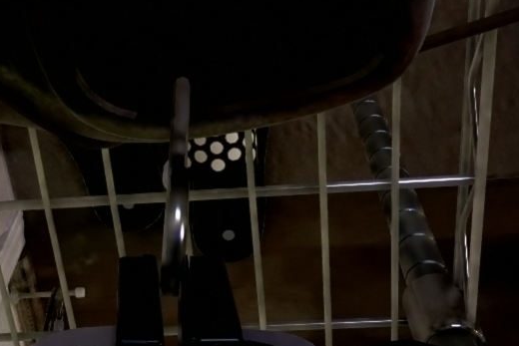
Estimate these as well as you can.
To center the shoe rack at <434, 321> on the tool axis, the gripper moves 0.124 meters right and 0.097 meters down.
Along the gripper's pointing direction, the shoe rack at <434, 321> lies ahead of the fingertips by 0.205 meters.
